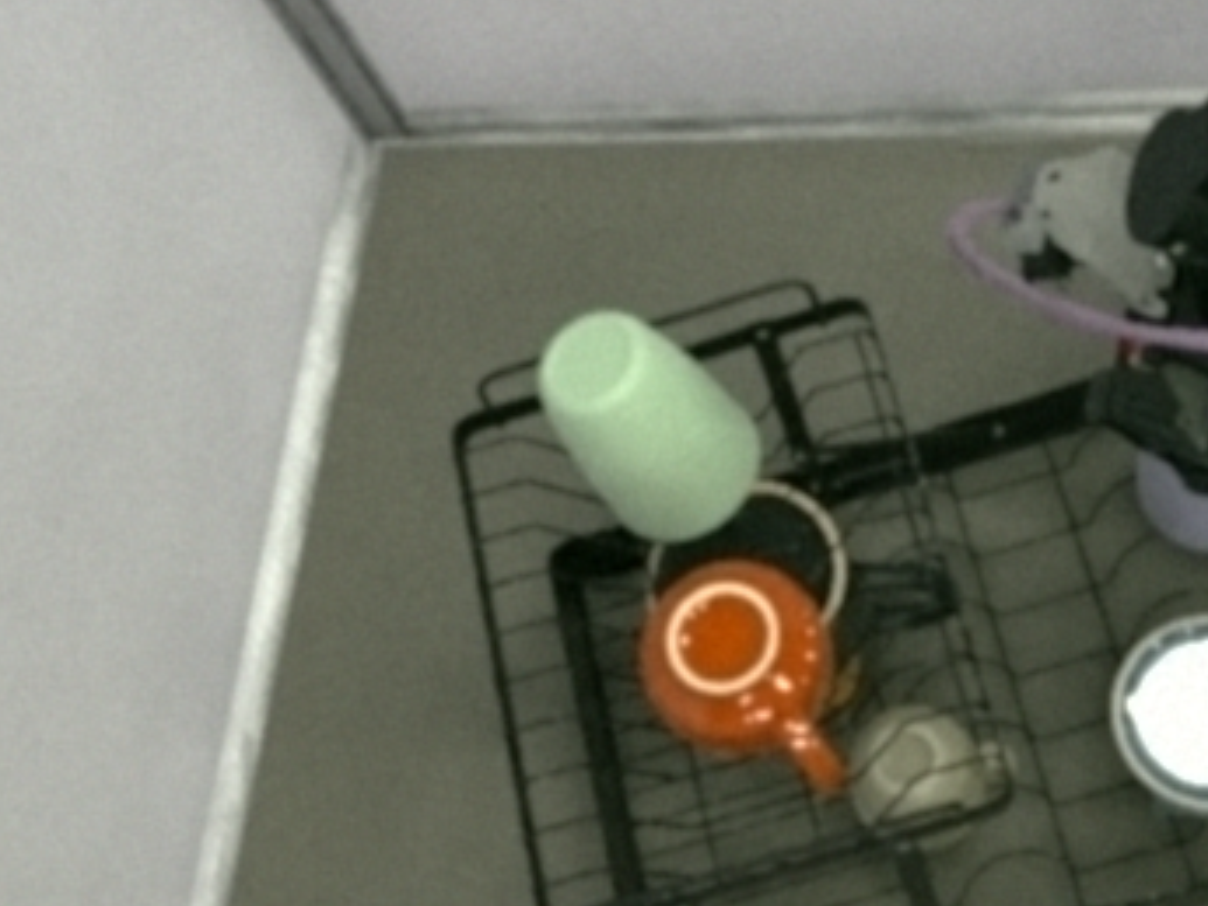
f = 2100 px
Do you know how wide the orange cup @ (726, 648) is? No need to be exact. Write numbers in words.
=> Eight centimetres.
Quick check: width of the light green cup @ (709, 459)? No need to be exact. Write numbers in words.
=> Seven centimetres.
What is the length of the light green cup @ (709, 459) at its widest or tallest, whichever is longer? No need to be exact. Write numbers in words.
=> Twelve centimetres.
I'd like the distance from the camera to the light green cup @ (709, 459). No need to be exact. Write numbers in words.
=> Ninety-six centimetres.
